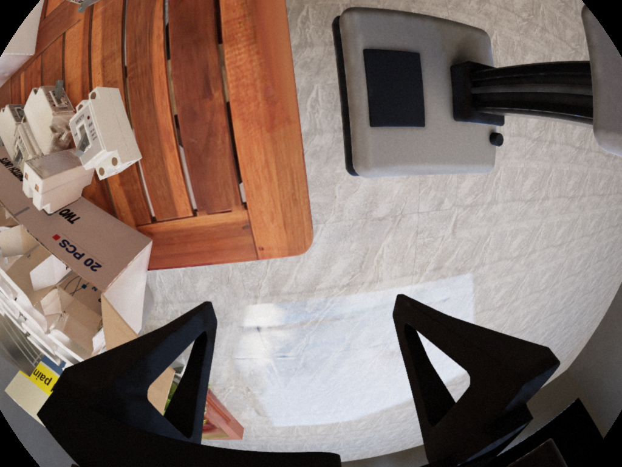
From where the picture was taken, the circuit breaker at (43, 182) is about 114 mm away.
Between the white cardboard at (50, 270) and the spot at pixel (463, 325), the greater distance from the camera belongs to the white cardboard at (50, 270).
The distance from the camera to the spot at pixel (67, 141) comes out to 163 mm.
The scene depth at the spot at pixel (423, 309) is 86 mm.
